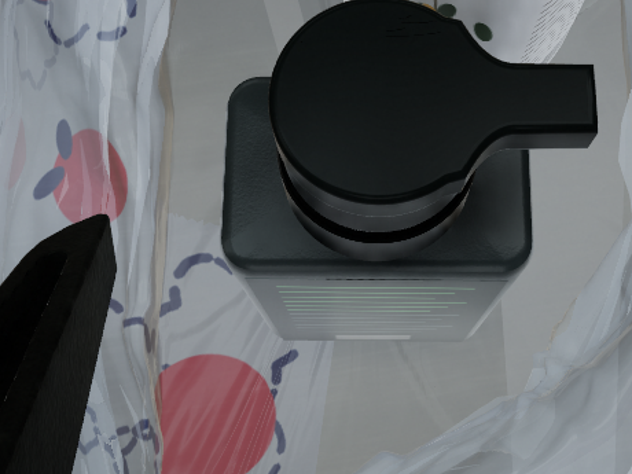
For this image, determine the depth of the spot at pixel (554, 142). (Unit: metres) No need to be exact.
0.14 metres

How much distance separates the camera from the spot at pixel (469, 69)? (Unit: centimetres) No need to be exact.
14 centimetres

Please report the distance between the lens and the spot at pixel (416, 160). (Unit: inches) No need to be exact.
6 inches

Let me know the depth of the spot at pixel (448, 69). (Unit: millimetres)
143 millimetres

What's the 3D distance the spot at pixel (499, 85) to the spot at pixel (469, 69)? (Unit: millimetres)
5 millimetres

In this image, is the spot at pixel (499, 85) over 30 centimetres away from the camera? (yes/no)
No

